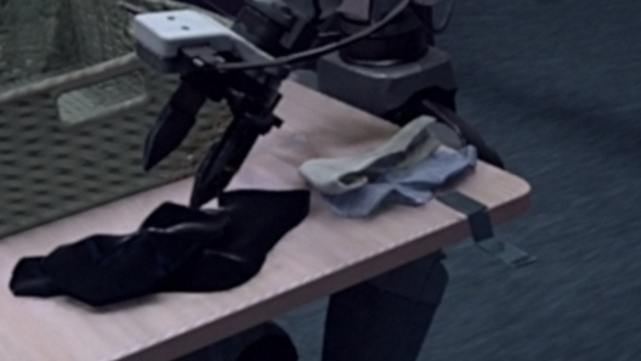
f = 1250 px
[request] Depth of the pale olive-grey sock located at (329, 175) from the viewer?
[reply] 0.99 m
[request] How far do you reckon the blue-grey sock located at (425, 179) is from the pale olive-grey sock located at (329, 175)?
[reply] 0.08 m
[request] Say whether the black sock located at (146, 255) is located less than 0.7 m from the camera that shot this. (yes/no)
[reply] no
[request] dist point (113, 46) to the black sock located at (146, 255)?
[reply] 0.46 m
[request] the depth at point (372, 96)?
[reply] 1.28 m
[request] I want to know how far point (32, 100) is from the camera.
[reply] 0.97 m
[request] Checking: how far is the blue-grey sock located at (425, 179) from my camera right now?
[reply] 1.00 m
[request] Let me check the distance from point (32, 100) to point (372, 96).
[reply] 0.42 m
